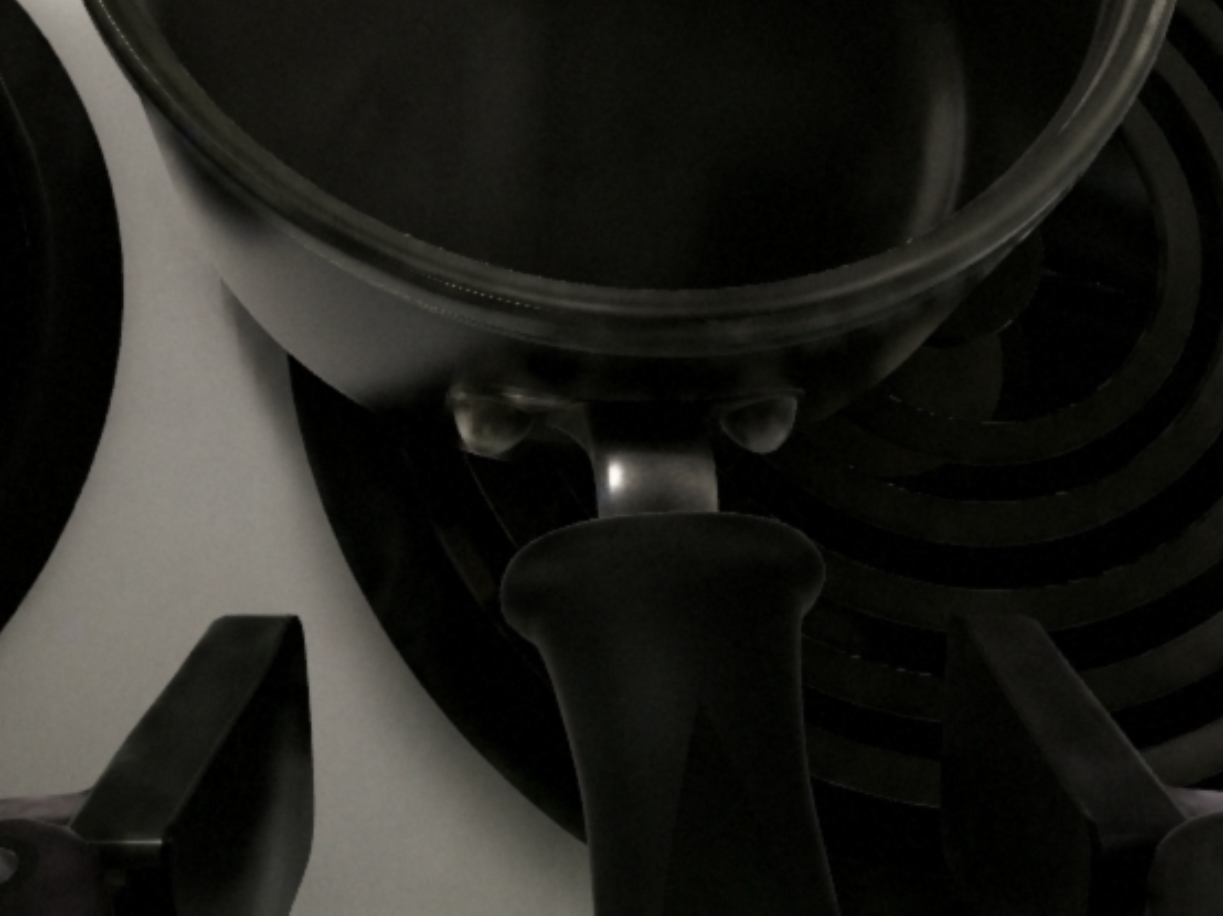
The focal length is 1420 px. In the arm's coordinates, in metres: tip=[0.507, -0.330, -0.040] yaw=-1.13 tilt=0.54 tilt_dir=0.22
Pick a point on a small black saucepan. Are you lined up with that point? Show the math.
Small black saucepan: at (661, 630)
Spot straight below the gripper: (591, 727)
Offset right in the image ≈ 0.007 m
Offset up in the image ≈ 0.010 m
Image right, in the arm's axes = (cos(yaw), sin(yaw)) = (cos(-1.13), sin(-1.13)) = (0.427, -0.904)
Image up, in the arm's axes = (-sin(yaw), cos(yaw)) = (0.904, 0.427)
Move = offset right · image right + offset up · image up = 0.007 · (0.427, -0.904) + 0.010 · (0.904, 0.427) = (0.012, -0.002) m
Target = tip + move = (0.507, -0.330) + (0.012, -0.002) = (0.519, -0.332) m
Length of the move = √(0.012² + (-0.002)²) = 0.012 m
Lined up (within 0.02 m)? 0.012 < 0.02, so yes
